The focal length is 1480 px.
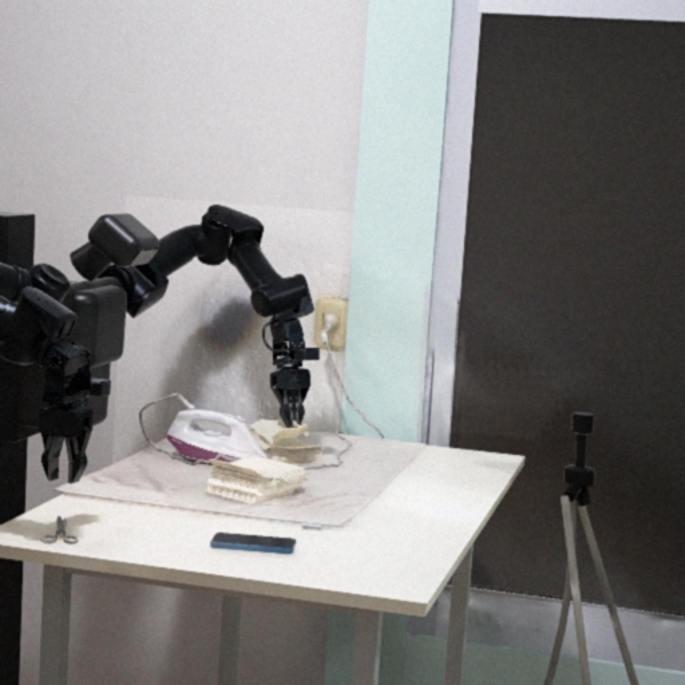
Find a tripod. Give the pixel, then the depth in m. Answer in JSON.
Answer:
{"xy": [578, 488], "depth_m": 3.249}

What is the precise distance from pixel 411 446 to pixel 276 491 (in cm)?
73.0

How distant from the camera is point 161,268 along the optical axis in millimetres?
3457

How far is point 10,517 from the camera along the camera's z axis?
3.29 meters

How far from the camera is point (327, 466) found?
3360mm

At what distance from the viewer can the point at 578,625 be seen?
320.9cm

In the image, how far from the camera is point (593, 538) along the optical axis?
327.3cm

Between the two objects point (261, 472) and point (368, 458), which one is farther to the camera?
point (368, 458)

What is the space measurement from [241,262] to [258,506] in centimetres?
78.8

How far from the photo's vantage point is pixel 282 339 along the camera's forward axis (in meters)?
3.46

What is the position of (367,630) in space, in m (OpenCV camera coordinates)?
(0.042, 0.492, 2.535)

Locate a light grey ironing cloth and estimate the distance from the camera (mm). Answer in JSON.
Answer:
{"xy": [163, 487], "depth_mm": 3040}

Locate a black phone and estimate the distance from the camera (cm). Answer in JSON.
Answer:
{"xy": [218, 539], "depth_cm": 266.6}

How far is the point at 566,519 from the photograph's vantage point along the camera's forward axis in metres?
3.23

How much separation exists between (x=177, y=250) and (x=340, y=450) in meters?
0.61

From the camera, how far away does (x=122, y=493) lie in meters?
2.98

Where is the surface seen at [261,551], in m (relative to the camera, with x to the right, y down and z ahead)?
(-0.144, 0.373, 2.647)

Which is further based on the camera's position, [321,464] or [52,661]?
[321,464]

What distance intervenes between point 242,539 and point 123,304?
77.6 centimetres

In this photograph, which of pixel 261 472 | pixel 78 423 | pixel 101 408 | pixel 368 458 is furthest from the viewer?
pixel 368 458
